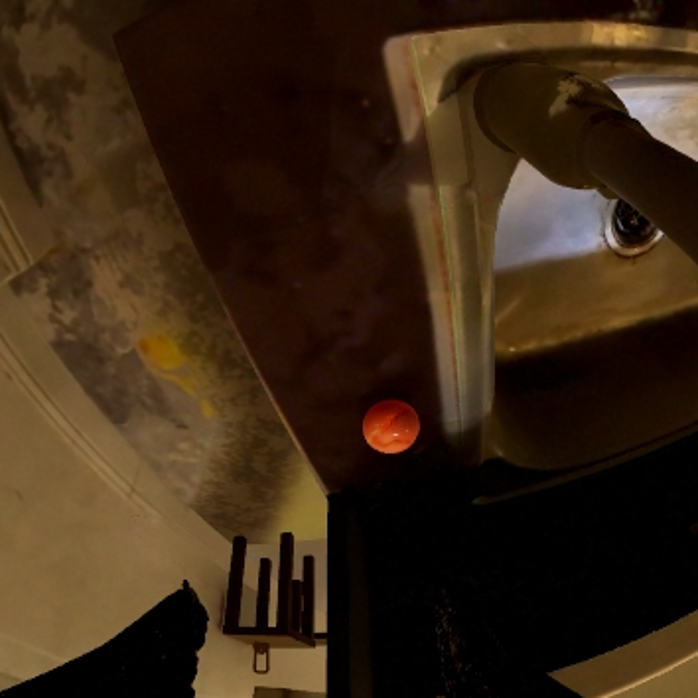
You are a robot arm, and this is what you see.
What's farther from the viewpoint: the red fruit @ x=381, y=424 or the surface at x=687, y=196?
The red fruit @ x=381, y=424

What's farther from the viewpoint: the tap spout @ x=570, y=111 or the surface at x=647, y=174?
The tap spout @ x=570, y=111

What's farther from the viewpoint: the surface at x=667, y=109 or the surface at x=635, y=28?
The surface at x=667, y=109

